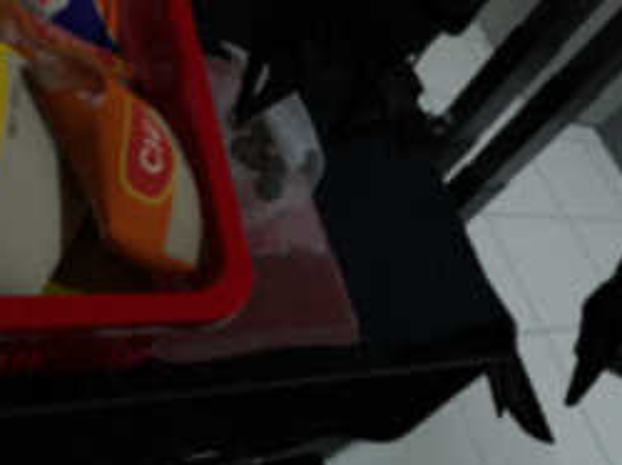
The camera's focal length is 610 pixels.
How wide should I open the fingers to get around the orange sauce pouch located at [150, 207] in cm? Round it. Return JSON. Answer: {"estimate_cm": 6}
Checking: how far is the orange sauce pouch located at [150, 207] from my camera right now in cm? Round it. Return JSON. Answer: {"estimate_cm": 31}
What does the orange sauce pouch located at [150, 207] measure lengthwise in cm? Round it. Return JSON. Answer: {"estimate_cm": 13}
